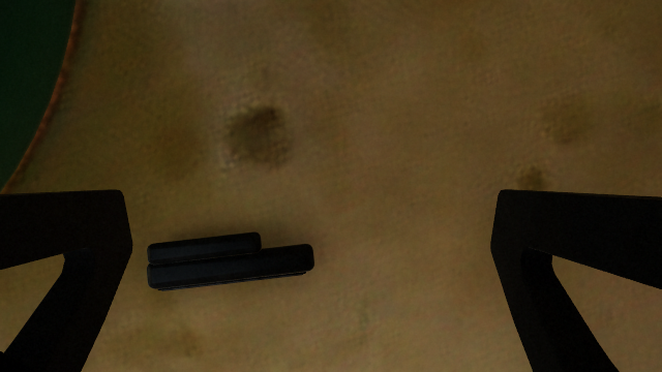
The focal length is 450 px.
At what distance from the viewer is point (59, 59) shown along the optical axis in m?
0.126

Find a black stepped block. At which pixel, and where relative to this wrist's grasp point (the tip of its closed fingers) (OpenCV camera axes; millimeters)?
(256, 266), offset (-17, 16, 31)

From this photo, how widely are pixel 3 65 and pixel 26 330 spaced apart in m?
0.069

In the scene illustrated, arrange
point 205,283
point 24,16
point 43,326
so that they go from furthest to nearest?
point 205,283 > point 24,16 > point 43,326

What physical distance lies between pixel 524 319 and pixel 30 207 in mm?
82

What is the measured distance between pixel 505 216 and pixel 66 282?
0.083m

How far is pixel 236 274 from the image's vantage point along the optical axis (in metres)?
0.126

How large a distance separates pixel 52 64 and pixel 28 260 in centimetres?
8.1

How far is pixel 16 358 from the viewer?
7.0 cm

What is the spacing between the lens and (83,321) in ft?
0.256

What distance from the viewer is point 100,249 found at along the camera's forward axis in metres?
0.084

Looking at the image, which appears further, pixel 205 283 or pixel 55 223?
pixel 205 283

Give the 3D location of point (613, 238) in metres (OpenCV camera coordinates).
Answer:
(0.036, 0.007, 0.056)

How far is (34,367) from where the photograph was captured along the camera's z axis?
0.069 metres

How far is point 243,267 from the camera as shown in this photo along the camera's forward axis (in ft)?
0.414

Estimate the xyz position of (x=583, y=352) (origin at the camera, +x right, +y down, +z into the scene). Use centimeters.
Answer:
(4.0, 2.6, 7.0)

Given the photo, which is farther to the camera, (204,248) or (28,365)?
(204,248)

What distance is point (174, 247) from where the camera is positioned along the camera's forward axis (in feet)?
0.406
